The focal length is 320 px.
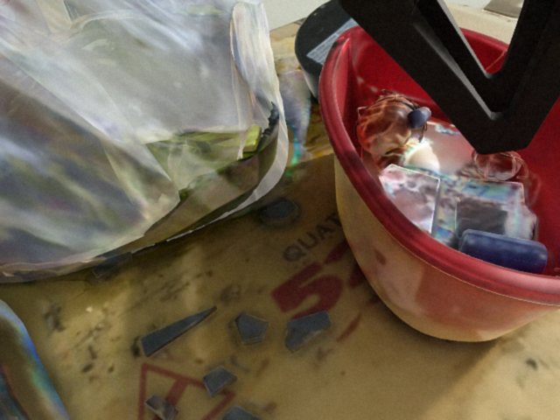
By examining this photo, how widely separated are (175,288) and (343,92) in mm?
166

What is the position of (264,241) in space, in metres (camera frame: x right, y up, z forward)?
(-0.010, -0.021, 0.208)

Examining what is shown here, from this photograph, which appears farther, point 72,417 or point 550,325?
point 550,325

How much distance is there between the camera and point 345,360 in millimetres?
159

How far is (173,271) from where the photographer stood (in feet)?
0.630

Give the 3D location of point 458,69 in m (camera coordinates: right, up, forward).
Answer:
(0.055, 0.043, 0.099)

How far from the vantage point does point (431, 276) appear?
11.9 cm

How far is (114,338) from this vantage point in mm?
166

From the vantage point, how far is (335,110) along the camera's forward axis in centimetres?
15.7

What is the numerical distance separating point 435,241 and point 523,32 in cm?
7.9

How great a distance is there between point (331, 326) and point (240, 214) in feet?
0.316

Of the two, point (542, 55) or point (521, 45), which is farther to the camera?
point (521, 45)

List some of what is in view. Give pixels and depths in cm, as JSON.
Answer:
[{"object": "grey chip", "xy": [299, 332], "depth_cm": 16.4}]

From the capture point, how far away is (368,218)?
143 mm

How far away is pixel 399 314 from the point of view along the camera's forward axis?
16.5cm

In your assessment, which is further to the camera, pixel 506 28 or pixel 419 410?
pixel 506 28

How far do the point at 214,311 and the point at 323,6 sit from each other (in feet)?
1.027

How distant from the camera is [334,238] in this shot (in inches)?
8.24
